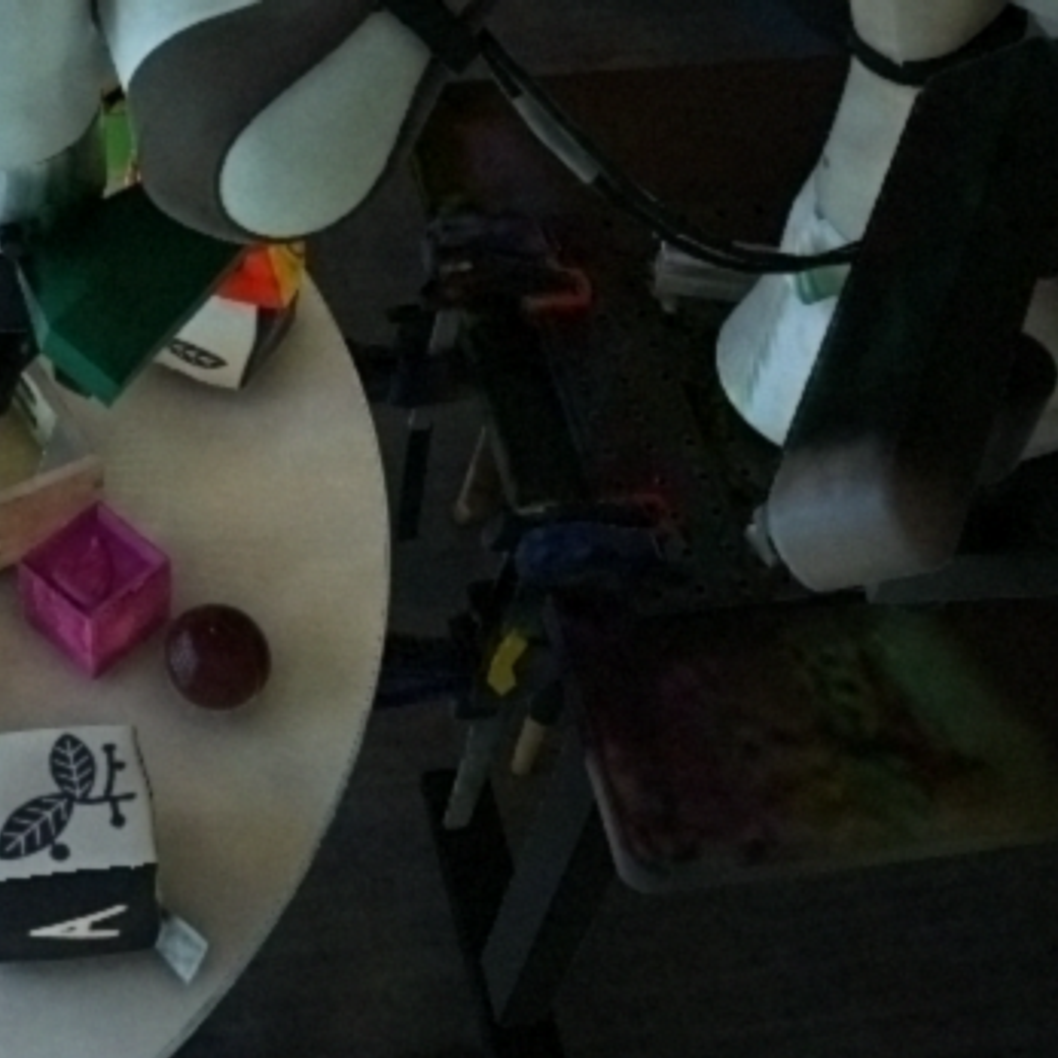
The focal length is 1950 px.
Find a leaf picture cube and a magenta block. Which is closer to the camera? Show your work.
Leaf picture cube: at (86, 803), depth: about 86.7 cm
Magenta block: at (117, 586), depth: about 97.2 cm
Comparison: 86.7 < 97.2
Closer to the camera: leaf picture cube
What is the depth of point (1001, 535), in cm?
53.8
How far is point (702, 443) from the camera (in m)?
1.14
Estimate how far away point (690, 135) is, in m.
1.31
